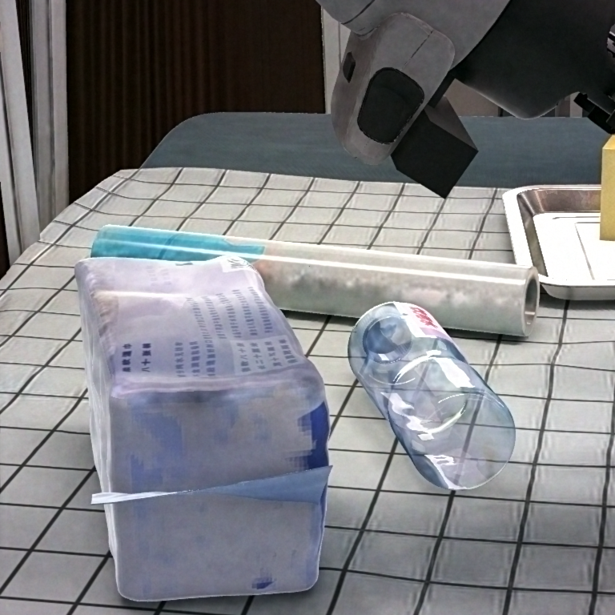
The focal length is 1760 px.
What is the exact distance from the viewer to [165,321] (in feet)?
2.697

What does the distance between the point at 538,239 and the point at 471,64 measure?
1.855ft

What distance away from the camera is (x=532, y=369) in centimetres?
104.1

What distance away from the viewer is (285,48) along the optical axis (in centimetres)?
215.8

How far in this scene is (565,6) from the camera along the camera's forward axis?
0.729 meters

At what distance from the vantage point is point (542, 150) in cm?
156.9

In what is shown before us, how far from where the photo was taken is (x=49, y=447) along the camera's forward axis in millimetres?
951

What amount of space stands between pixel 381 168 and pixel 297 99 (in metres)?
0.699

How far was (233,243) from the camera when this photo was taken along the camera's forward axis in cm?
115.8

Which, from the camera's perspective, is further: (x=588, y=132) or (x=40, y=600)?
(x=588, y=132)

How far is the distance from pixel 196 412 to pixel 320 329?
37.6cm

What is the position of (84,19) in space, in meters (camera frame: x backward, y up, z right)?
(-1.726, 0.283, -0.219)

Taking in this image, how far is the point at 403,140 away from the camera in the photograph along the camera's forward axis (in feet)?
2.465

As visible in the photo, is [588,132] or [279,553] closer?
[279,553]

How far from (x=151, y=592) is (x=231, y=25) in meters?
1.347

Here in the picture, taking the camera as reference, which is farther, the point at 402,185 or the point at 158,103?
the point at 158,103

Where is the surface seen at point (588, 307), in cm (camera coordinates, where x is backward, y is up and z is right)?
(-115.2, 0.0, 18.4)

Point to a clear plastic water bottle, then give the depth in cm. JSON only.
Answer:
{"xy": [399, 371], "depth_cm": 92.5}
